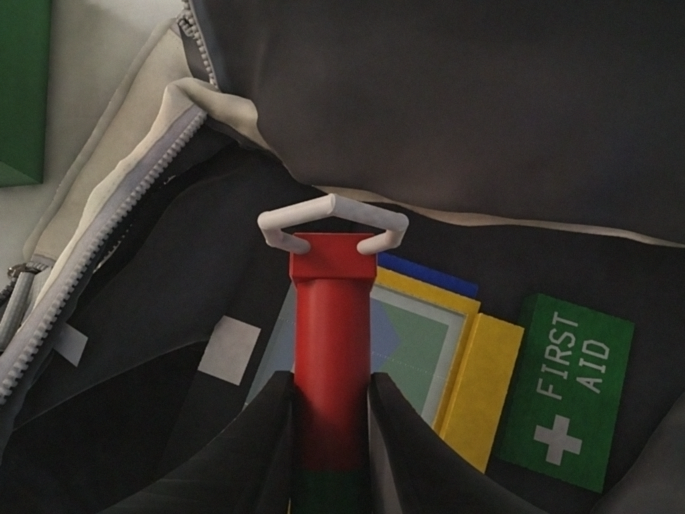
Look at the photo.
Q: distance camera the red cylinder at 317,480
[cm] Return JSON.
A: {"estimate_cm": 10.1}
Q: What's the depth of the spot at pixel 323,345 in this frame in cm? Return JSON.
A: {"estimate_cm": 10.9}
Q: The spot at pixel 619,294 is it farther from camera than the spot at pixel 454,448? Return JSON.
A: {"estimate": true}
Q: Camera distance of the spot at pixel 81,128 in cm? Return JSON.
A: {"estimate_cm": 32.9}
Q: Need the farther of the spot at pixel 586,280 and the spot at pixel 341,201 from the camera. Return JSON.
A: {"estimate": "spot at pixel 586,280"}
